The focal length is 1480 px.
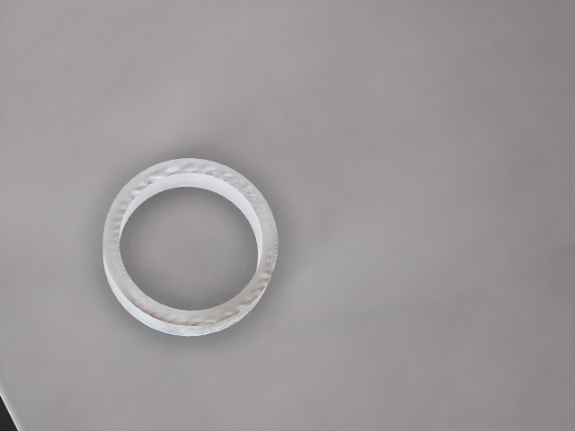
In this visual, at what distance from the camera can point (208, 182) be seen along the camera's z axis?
392 mm

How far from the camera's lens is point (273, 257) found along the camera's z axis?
0.382 meters

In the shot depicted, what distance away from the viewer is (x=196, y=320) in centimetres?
37.5

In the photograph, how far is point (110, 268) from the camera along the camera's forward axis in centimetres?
37.6

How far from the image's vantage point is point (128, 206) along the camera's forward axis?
0.381 metres

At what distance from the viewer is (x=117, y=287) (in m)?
0.376

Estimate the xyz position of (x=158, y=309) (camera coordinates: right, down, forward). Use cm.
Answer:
(-3.3, 2.4, 37.4)

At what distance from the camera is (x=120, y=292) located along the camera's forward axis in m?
0.375

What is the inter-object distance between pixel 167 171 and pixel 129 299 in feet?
0.117

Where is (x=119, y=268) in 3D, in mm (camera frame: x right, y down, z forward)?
(-43, 14, 376)

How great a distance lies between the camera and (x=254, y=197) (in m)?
0.386
